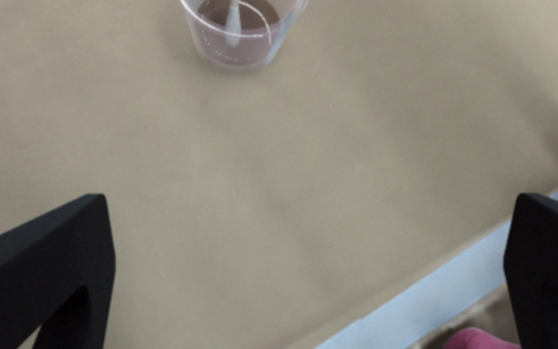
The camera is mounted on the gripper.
pixel (39, 126) camera distance = 20 cm
pixel (227, 208) range from camera = 20 cm
depth reading for pixel (460, 232) = 20 cm
